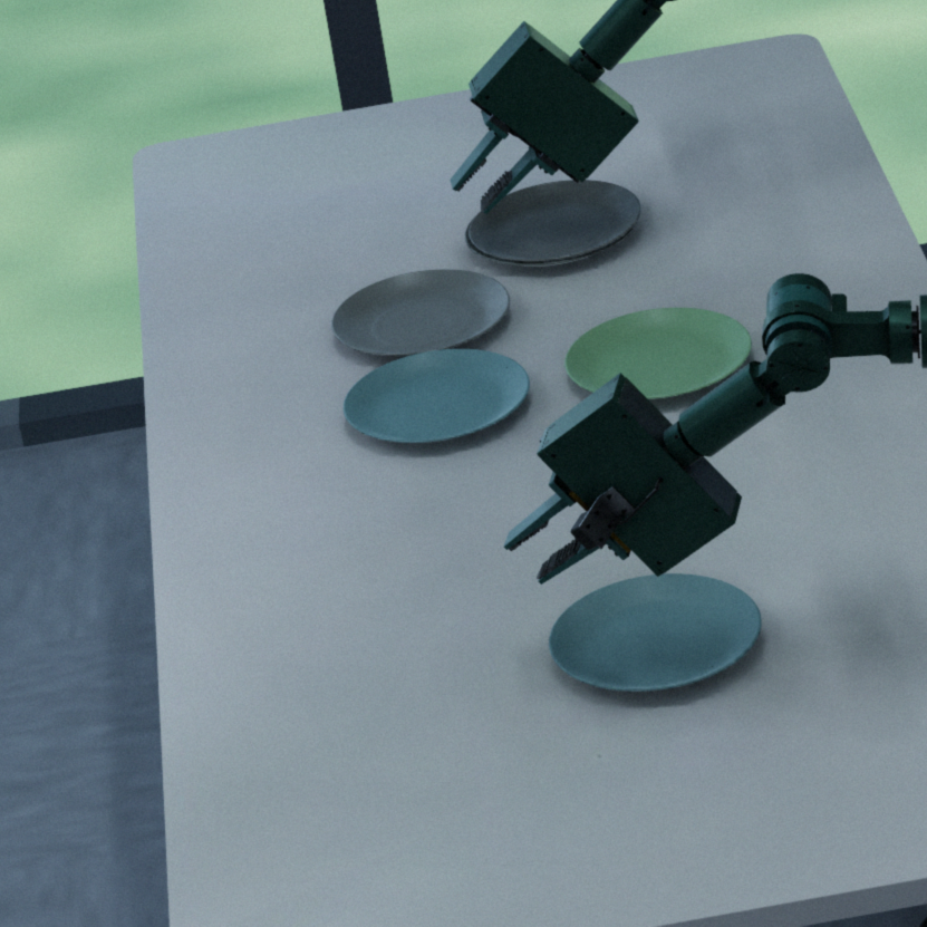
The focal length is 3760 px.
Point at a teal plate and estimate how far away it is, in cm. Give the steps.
Pixel: (404, 390)
Opposite edges: (343, 414), (528, 377)
Apparent size = √((528 - 343)² + (414 - 377)²) = 189 px
Physical size ≈ 18.3 cm
Distance = focal length · physical size / apparent size = 3760 · 18.3 / 189 = 364.1 cm
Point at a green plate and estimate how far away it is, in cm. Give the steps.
Pixel: (670, 346)
Opposite edges: (564, 365), (751, 341)
Apparent size = √((751 - 564)² + (365 - 341)²) = 189 px
Physical size ≈ 18.3 cm
Distance = focal length · physical size / apparent size = 3760 · 18.3 / 189 = 364.1 cm
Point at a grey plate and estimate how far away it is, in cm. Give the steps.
Pixel: (403, 320)
Opposite edges: (331, 327), (509, 296)
Apparent size = √((509 - 331)² + (327 - 296)²) = 181 px
Physical size ≈ 18.3 cm
Distance = focal length · physical size / apparent size = 3760 · 18.3 / 181 = 380.2 cm
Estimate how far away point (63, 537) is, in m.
5.096
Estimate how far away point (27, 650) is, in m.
4.846
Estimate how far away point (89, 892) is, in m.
4.349
